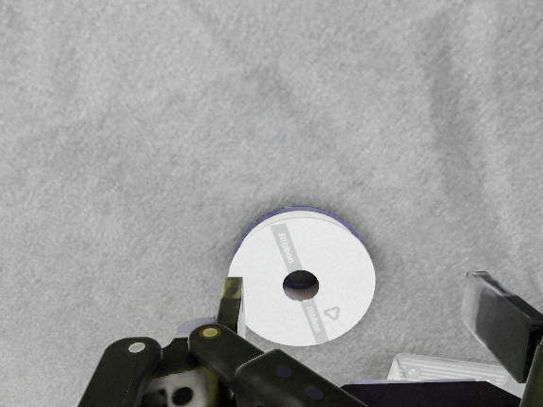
* **lens-to-white roll at column 267, row 311 distance:** 23.0 centimeters
* **the surface at column 200, row 84 or the surface at column 191, row 293 nearer camera:** the surface at column 200, row 84
* **nearest to cam (the surface at column 30, row 270|the surface at column 500, row 354):** the surface at column 500, row 354
